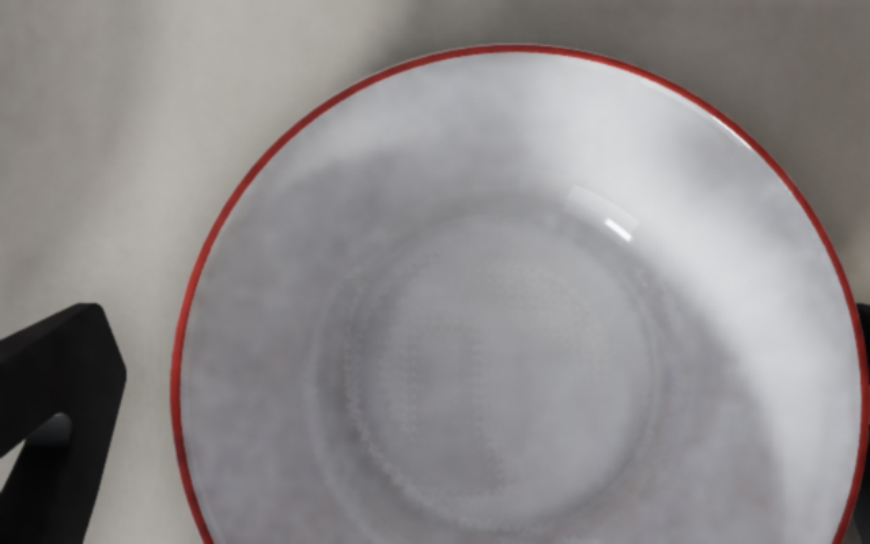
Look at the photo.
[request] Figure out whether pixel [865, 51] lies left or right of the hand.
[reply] Right
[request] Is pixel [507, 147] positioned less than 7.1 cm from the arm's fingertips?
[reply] Yes
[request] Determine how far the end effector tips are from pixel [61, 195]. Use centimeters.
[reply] ~7.8 cm
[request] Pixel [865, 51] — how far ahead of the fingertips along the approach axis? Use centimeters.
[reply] ~5.4 cm
